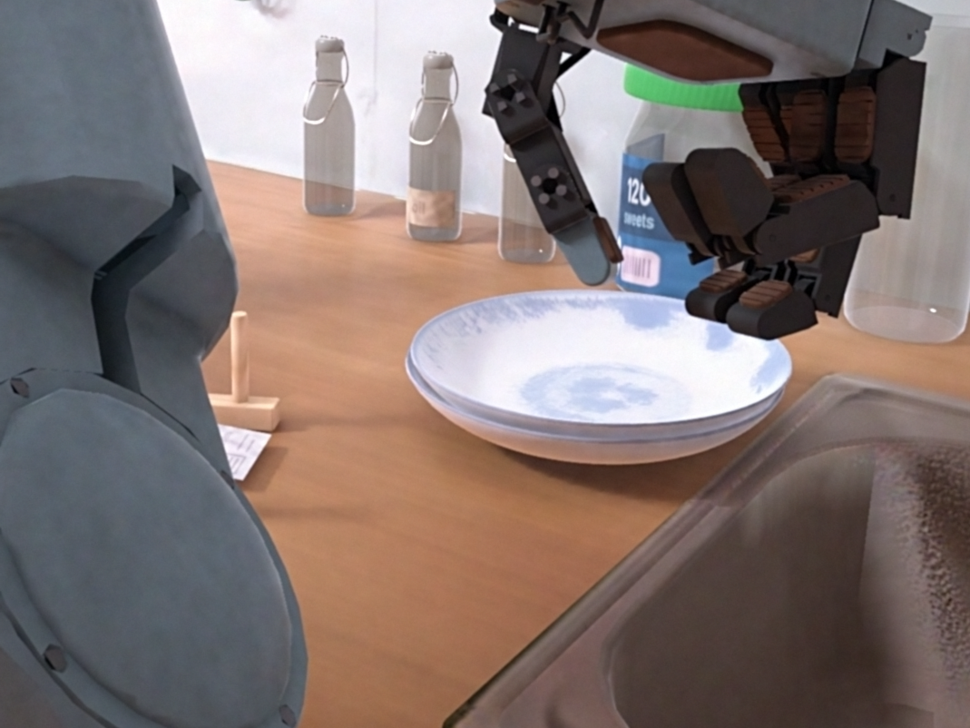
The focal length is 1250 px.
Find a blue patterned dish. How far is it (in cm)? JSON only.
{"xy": [680, 443], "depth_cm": 59.5}
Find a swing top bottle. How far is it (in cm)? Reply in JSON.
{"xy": [431, 211], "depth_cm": 101.3}
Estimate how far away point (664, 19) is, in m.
0.388
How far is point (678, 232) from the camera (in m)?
0.410
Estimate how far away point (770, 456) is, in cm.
66.0
